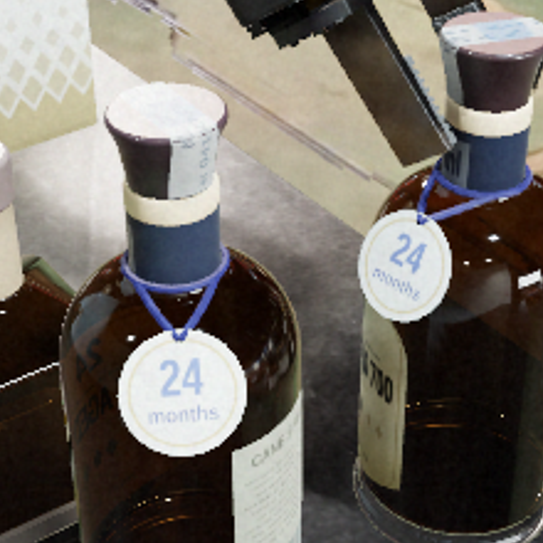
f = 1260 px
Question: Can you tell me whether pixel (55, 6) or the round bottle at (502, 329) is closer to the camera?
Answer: The round bottle at (502, 329).

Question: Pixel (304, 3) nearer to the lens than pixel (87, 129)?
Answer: Yes.

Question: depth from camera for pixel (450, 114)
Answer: About 49.3 centimetres.

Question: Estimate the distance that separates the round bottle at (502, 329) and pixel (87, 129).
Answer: About 49.5 centimetres.

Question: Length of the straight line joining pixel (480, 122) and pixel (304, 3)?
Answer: About 8.3 centimetres.

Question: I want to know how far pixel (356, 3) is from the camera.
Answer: About 44.6 centimetres.

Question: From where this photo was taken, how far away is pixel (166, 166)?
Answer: About 42.1 centimetres.

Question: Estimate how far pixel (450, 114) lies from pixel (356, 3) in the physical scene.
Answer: About 7.0 centimetres.

